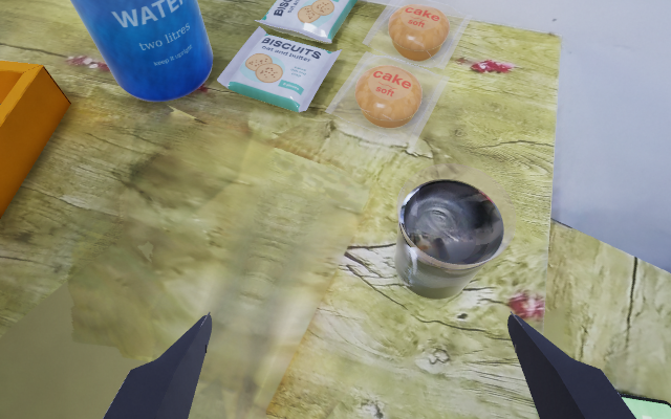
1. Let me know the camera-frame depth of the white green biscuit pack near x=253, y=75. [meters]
Maybe 0.443 meters.
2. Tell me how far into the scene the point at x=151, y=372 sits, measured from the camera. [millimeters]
It's 118 millimeters away.
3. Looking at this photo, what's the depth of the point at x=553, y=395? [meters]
Roughly 0.121 meters from the viewpoint.
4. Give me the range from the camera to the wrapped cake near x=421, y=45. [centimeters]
45.2 centimeters or so.
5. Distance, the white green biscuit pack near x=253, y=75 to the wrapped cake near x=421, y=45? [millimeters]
Best guess: 175 millimeters.
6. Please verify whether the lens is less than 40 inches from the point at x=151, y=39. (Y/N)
Y
